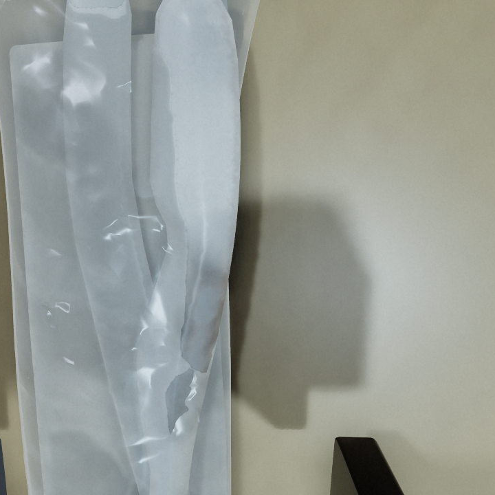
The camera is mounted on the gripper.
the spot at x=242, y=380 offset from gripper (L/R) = right: 1.6cm
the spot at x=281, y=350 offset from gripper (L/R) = right: 2.5cm
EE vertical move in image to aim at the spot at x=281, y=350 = up
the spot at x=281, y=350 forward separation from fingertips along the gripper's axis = 1.9cm
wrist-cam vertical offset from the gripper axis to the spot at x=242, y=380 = up: 0.8cm
